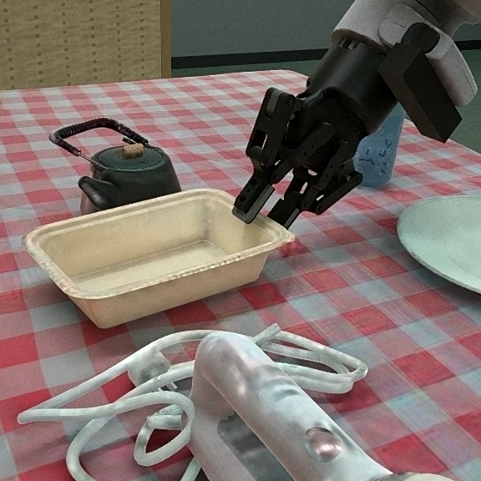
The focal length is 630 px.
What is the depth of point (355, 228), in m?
0.627
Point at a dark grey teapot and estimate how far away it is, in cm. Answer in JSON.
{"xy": [95, 197], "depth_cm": 54.9}
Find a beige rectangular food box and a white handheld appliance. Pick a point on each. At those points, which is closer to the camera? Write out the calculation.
Beige rectangular food box: pixel (150, 261), depth ~ 54.1 cm
White handheld appliance: pixel (270, 415), depth ~ 26.9 cm
Comparison: 26.9 < 54.1
Closer: white handheld appliance
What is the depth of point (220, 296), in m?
0.507
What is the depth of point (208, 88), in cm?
105.2
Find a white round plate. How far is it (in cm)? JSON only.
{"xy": [462, 238], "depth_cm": 60.6}
